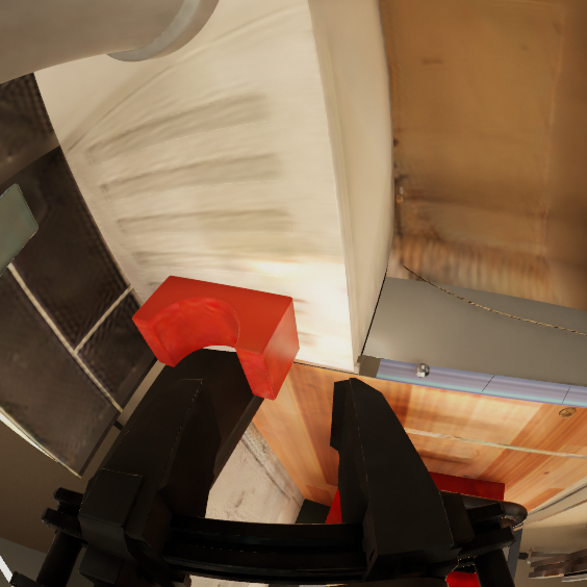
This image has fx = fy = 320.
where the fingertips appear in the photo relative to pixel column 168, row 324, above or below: below
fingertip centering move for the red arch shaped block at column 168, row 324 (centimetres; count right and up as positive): (-5, 1)
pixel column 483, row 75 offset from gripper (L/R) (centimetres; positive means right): 10
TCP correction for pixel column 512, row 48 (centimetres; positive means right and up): (11, 14)
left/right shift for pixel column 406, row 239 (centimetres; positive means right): 7
